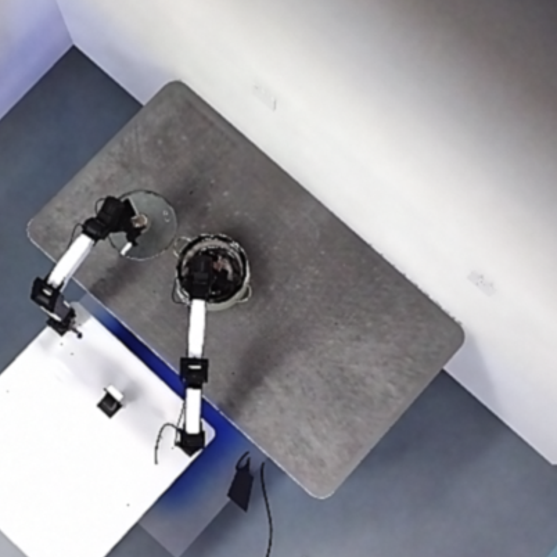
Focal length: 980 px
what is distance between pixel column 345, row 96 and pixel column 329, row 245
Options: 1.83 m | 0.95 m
0.95 m
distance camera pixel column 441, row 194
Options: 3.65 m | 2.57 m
2.57 m
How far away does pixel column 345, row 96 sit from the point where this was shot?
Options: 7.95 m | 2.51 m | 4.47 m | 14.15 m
2.51 m
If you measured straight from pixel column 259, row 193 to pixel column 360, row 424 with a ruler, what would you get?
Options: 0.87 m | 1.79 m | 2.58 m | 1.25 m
0.87 m
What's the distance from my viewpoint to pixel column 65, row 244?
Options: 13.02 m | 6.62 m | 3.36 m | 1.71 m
3.36 m
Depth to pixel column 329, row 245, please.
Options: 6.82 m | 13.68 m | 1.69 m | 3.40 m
3.40 m
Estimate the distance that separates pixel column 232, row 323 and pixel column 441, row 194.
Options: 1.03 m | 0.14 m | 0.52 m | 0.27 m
1.03 m
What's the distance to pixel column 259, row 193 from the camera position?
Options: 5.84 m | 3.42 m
3.42 m
